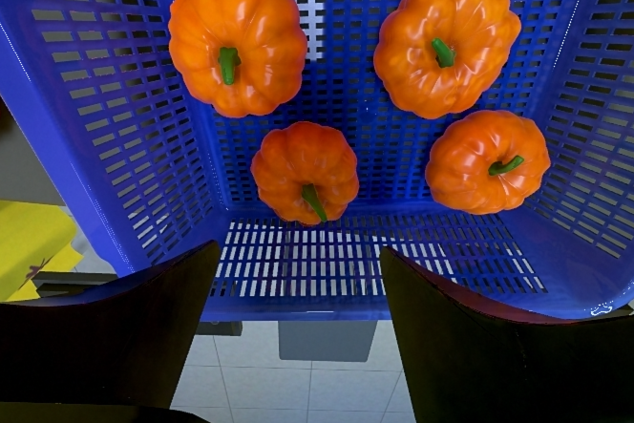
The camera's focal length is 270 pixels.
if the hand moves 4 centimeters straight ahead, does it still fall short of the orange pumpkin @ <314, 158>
Yes
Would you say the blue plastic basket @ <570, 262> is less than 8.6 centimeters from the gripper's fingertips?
No
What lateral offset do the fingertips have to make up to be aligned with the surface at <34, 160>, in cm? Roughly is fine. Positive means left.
+24
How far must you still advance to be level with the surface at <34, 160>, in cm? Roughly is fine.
10
